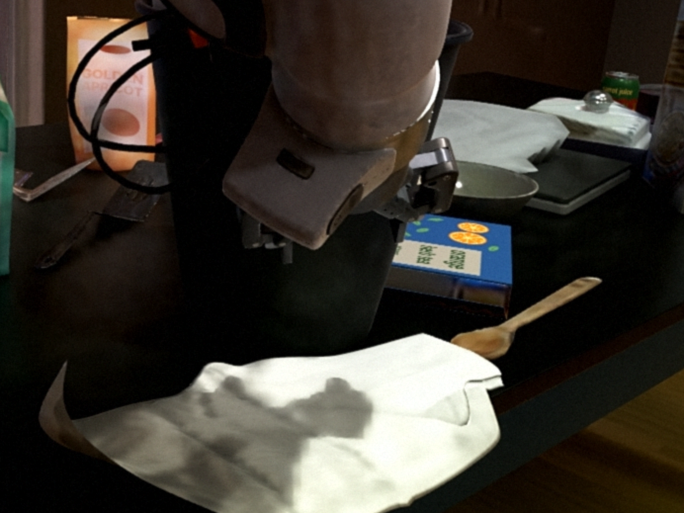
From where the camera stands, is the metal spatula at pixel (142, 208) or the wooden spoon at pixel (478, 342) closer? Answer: the wooden spoon
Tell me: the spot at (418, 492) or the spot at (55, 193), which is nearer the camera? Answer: the spot at (418, 492)
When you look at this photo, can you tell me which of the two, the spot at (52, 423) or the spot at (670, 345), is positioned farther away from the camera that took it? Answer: the spot at (670, 345)
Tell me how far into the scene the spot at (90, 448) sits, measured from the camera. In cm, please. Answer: 70.8 cm
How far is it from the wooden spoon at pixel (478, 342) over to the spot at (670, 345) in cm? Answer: 33.3 cm
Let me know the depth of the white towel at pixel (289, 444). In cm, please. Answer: 76.8 cm
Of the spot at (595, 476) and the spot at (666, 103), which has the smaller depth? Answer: the spot at (666, 103)
